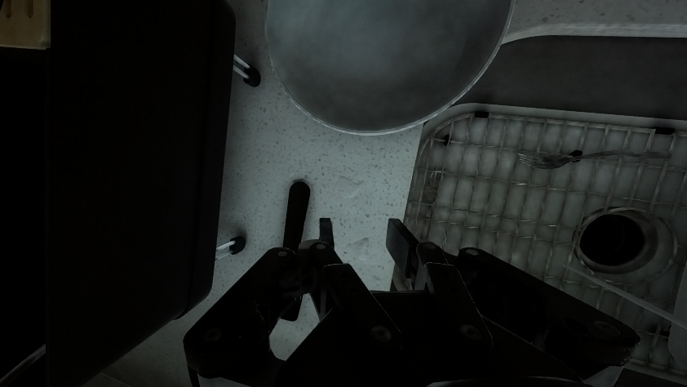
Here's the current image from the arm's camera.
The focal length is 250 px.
Give the 3D distance separating the spot at pixel column 270, row 149 and the metal sink grid at column 446, row 140. [cm]
approx. 31.4 cm
Give the 3D distance separating the black scoop at column 302, row 190 and the black dish drying rack at column 225, row 18. [cm]
approx. 17.0 cm
Give the 3D distance separating the spot at pixel column 278, row 73 and the fork at column 547, row 162. [cm]
approx. 43.4 cm
Give the 3D distance separating the spot at pixel column 197, row 323 and the spot at pixel column 321, row 20. [cm]
approx. 27.7 cm
